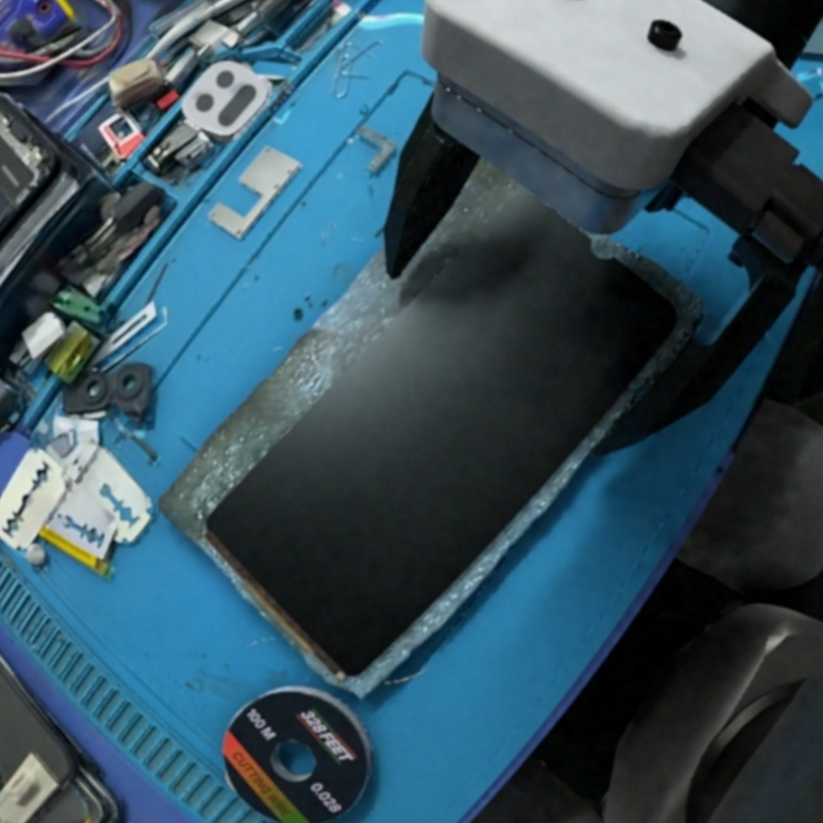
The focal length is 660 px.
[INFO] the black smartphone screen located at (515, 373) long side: 16.3 cm
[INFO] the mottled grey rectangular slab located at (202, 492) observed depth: 21.9 cm
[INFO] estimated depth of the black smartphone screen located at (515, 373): 21.0 cm
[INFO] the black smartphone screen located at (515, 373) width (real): 7.3 cm
